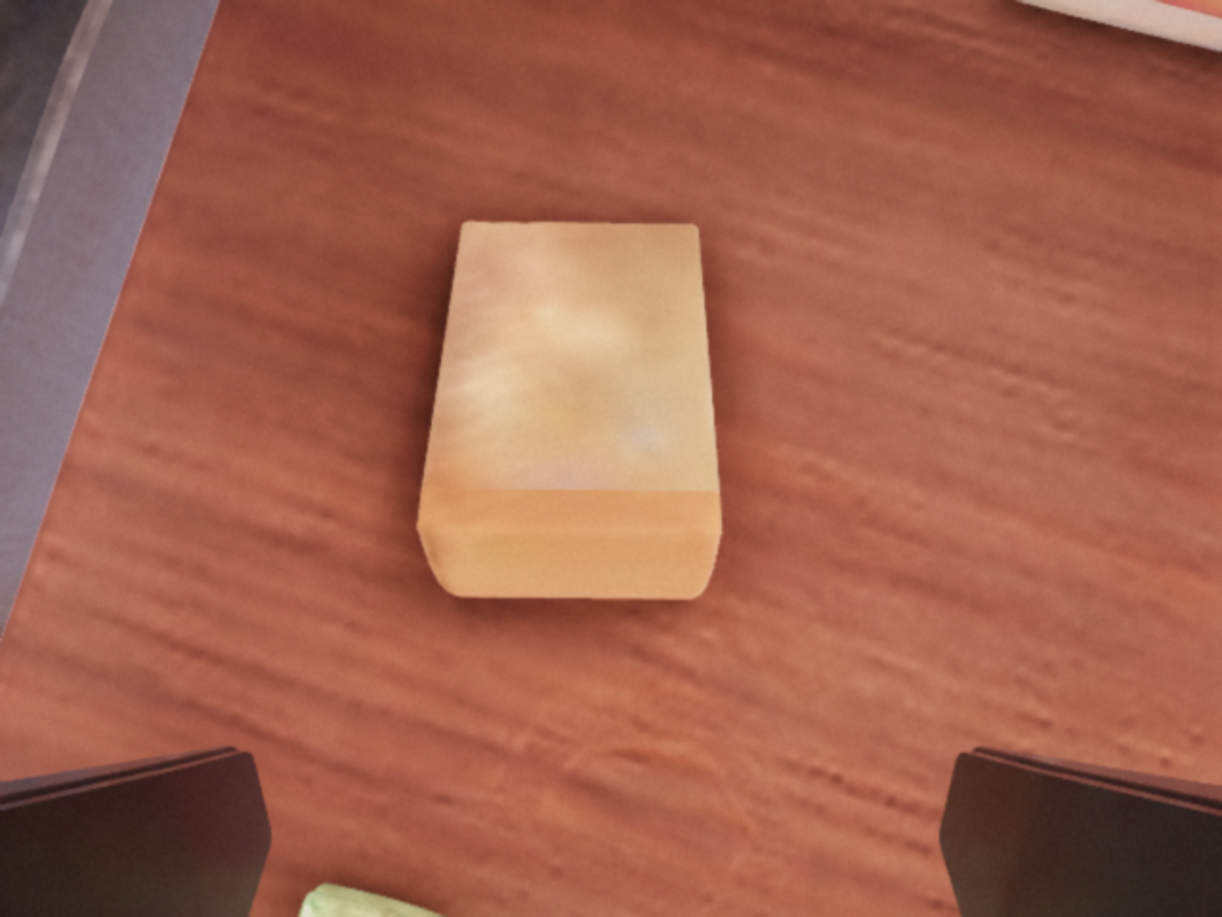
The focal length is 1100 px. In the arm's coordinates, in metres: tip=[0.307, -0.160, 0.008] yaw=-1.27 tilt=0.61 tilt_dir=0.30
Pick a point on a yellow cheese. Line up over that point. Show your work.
Yellow cheese: at (545, 434)
Where the gripper would land: (605, 676)
Gap right in the image ≈ -0.008 m
Gap up in the image ≈ 0.035 m
Image right, in the arm's axes = (cos(yaw), sin(yaw)) = (cos(-1.27), sin(-1.27)) = (0.296, -0.955)
Image up, in the arm's axes = (-sin(yaw), cos(yaw)) = (0.955, 0.296)
Move = gap right * image right + gap up * image up = -0.008 * (0.296, -0.955) + 0.035 * (0.955, 0.296) = (0.031, 0.018) m
Target = tip + move = (0.307, -0.160) + (0.031, 0.018) = (0.338, -0.142) m
Length of the move = sqrt(0.031^2 + 0.018^2) = 0.036 m
Lined up before the move (within 0.02 m)? 0.036 >= 0.02, so no
